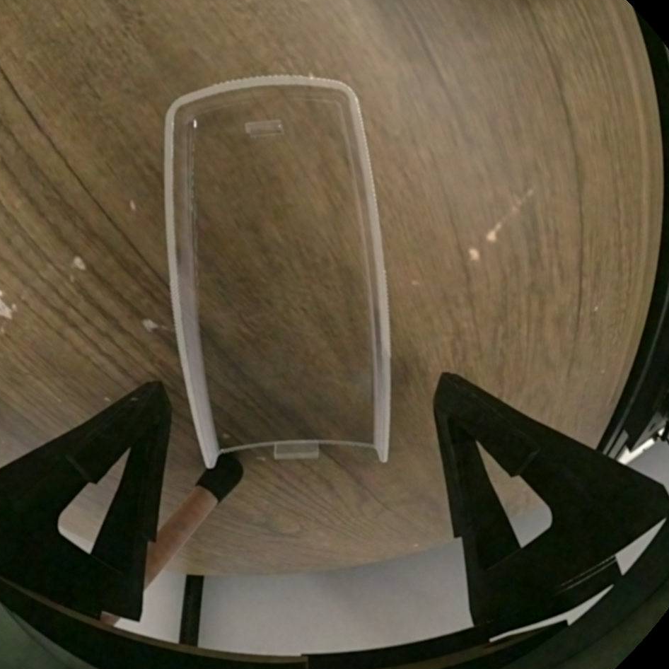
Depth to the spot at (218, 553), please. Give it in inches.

12.1 inches from the camera.

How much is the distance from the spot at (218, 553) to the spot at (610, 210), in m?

Estimated: 0.452 metres.

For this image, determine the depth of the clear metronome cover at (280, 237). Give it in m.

0.081 metres, roughly.

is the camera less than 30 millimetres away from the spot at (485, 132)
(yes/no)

no

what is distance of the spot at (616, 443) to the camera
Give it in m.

Its depth is about 0.246 metres.

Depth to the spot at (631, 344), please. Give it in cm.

Somewhere near 13.8 centimetres.

